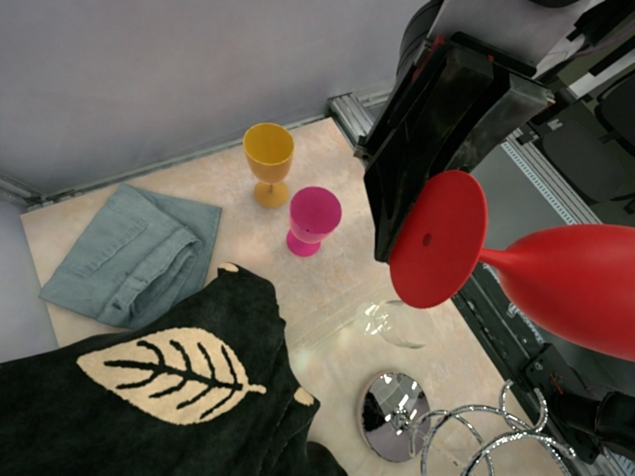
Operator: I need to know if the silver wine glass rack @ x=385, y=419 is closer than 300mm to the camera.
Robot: no
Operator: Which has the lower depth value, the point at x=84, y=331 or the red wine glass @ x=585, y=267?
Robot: red wine glass @ x=585, y=267
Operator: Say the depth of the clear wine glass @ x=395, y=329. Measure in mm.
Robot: 387
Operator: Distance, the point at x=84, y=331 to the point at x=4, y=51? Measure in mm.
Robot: 417
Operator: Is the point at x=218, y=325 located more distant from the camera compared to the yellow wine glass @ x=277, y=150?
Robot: no
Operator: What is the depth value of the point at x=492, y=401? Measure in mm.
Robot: 458
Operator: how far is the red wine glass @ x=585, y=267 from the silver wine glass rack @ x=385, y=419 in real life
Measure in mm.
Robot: 417
